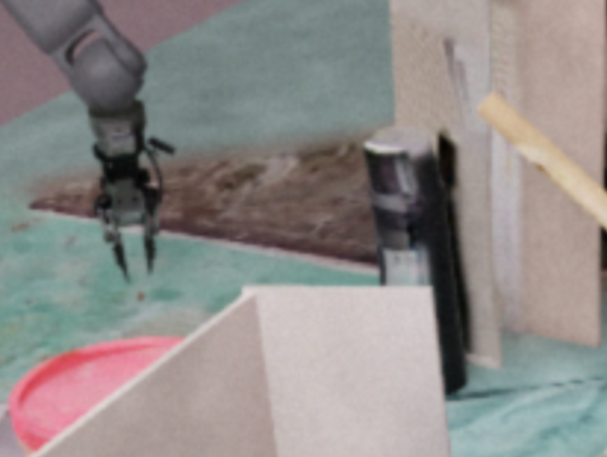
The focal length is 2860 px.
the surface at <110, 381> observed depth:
315 cm
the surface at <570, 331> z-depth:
364 cm
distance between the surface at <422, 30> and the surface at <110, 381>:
64 cm
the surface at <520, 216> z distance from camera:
363 cm
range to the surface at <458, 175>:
353 cm
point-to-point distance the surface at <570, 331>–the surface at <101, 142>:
68 cm
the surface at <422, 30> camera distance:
349 cm
